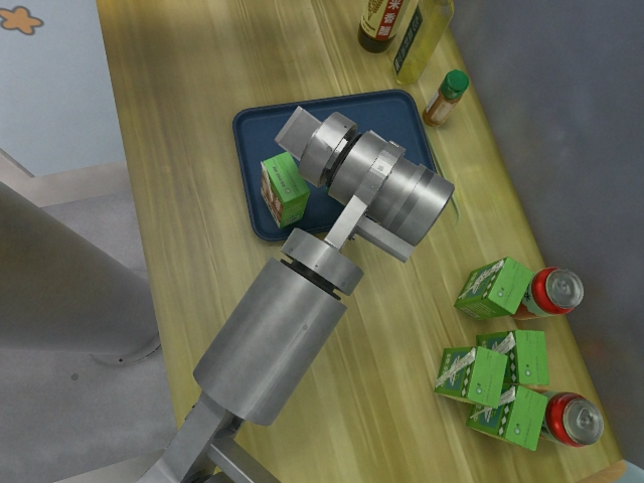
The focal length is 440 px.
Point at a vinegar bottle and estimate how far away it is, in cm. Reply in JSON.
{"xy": [370, 34], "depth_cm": 69.9}
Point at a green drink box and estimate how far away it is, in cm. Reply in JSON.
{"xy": [514, 413], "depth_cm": 50.9}
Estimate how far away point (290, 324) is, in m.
0.258
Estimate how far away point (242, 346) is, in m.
0.258
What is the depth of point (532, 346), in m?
0.531
